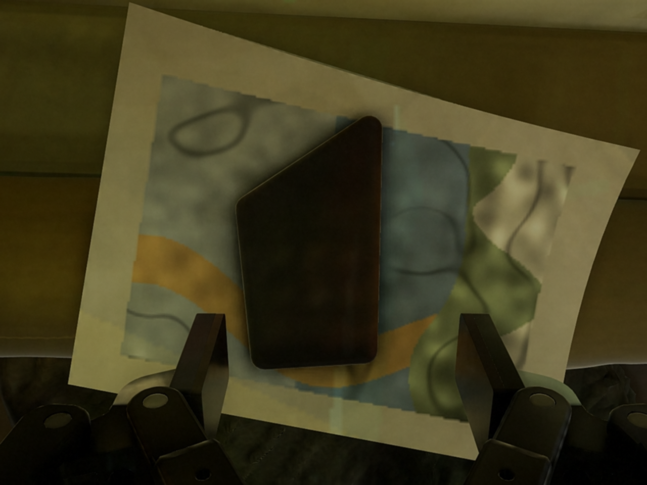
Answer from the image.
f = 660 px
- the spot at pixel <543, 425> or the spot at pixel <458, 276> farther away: The spot at pixel <458, 276>.
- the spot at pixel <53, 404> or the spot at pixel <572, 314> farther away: The spot at pixel <572, 314>.
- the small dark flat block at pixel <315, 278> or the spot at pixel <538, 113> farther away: The spot at pixel <538, 113>.
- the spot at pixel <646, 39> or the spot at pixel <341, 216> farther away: The spot at pixel <646, 39>.
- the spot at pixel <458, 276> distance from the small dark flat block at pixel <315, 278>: 5.6 cm.
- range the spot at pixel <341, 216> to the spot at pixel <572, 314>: 9.8 cm.
